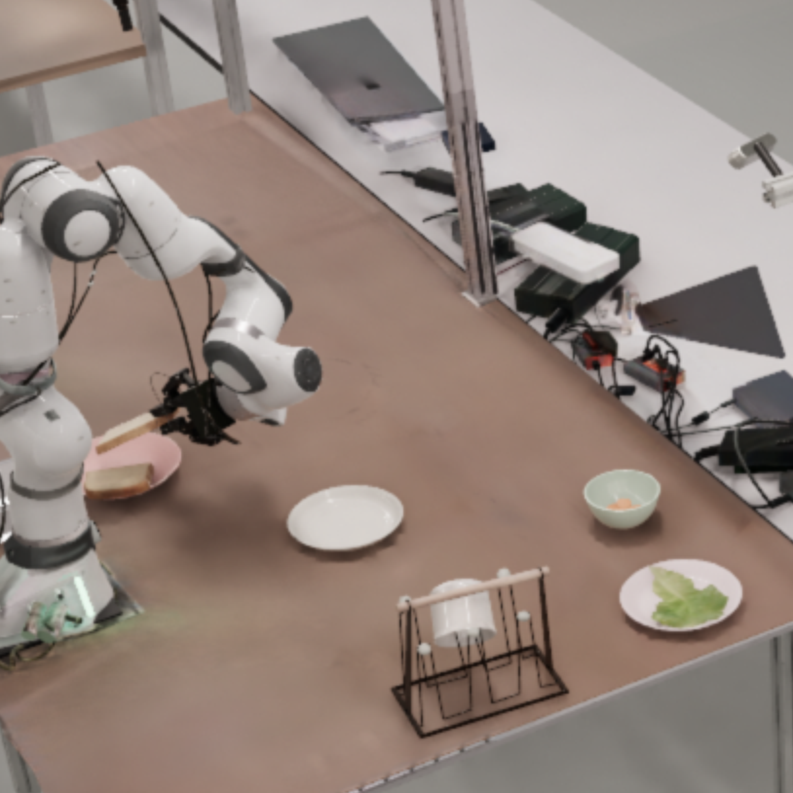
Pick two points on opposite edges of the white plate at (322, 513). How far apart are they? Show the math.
Physical size ≈ 18.2 cm
Edge pixels: (288, 518), (400, 518)
Size in pixels = 400 - 288 = 112 px
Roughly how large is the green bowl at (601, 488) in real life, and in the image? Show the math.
Physical size ≈ 11.7 cm
Edge pixels: (584, 498), (658, 498)
Size in pixels = 658 - 584 = 74 px
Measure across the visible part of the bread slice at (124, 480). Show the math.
Physical size ≈ 11.0 cm
Edge pixels: (83, 487), (151, 477)
Size in pixels = √((151 - 83)² + (487 - 477)²) = 69 px
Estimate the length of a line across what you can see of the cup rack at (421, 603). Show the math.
Physical size ≈ 22.4 cm
Edge pixels: (403, 670), (549, 629)
Size in pixels = √((549 - 403)² + (670 - 629)²) = 152 px
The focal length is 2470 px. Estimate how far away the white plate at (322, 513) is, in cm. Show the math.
Depth = focal length · physical size / size in pixels = 2470 · 18.2 / 112 = 401.4 cm
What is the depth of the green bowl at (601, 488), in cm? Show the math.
Depth = focal length · physical size / size in pixels = 2470 · 11.7 / 74 = 390.5 cm
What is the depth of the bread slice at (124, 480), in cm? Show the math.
Depth = focal length · physical size / size in pixels = 2470 · 11.0 / 69 = 393.8 cm
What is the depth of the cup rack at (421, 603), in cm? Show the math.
Depth = focal length · physical size / size in pixels = 2470 · 22.4 / 152 = 364.0 cm
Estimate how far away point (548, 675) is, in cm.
361.8
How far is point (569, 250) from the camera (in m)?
4.61
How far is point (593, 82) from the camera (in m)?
5.46
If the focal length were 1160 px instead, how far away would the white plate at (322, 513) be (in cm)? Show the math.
Depth = focal length · physical size / size in pixels = 1160 · 18.2 / 112 = 188.5 cm
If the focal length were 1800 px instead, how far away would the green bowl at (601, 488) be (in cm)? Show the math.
Depth = focal length · physical size / size in pixels = 1800 · 11.7 / 74 = 284.6 cm
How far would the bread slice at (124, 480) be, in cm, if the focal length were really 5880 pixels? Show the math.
Depth = focal length · physical size / size in pixels = 5880 · 11.0 / 69 = 937.4 cm
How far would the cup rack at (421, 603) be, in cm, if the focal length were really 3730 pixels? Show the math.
Depth = focal length · physical size / size in pixels = 3730 · 22.4 / 152 = 549.7 cm
